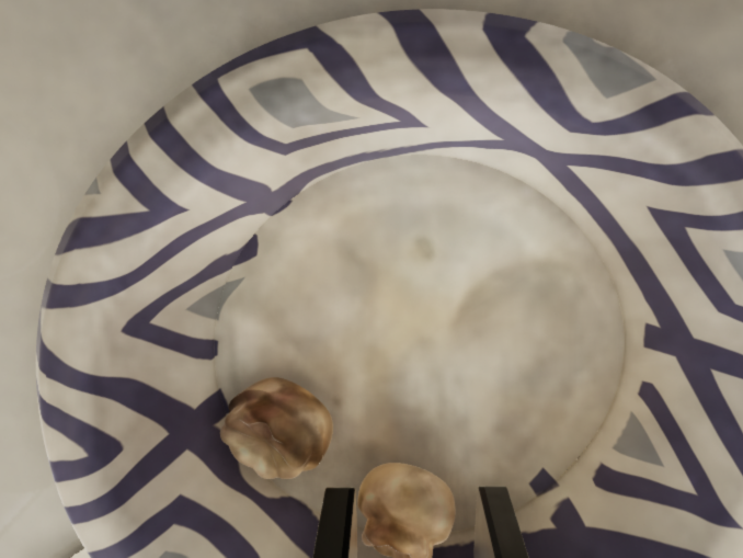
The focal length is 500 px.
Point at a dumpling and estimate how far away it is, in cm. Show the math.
Location: (412, 492)
Edge pixels: (359, 510), (455, 510)
Apparent span = 455 - 359 = 96 px
Actual span ≈ 2.4 cm
Depth = focal length × actual span / apparent span = 500 × 2.4 / 96 = 12.5 cm
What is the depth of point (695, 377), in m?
0.11
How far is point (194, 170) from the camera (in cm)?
8.5
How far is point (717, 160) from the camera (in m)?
0.08
